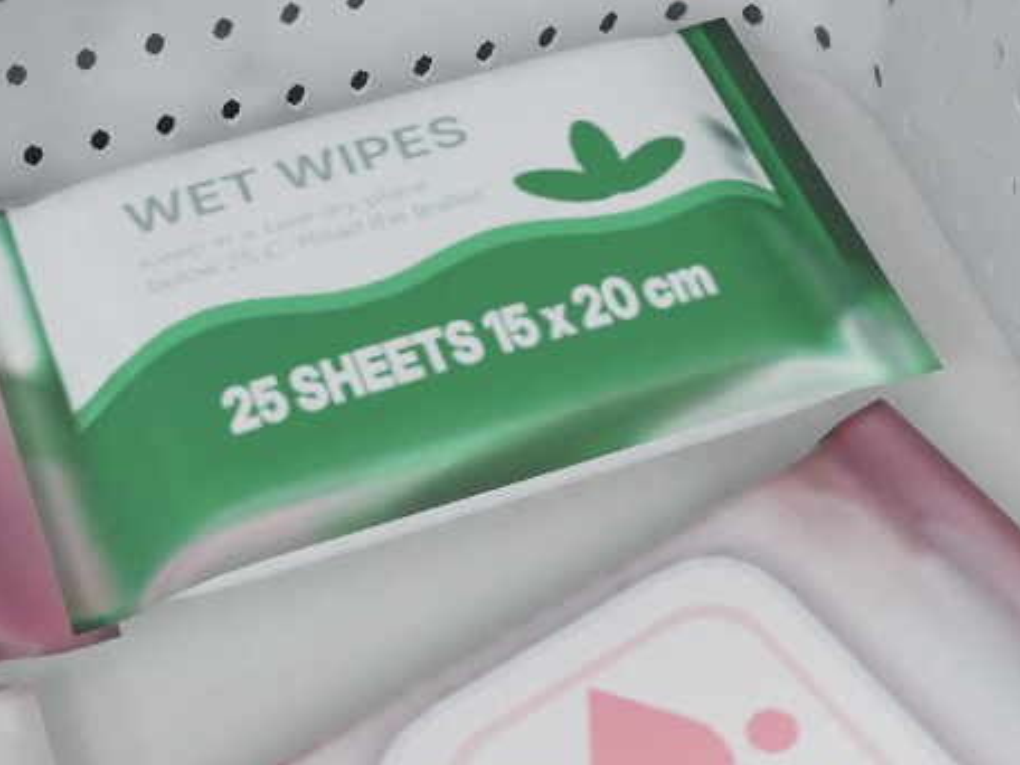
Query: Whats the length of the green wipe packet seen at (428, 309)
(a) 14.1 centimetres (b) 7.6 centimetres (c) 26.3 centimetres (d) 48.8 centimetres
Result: a
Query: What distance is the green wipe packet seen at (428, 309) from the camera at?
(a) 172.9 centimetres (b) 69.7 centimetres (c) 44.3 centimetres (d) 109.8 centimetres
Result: c
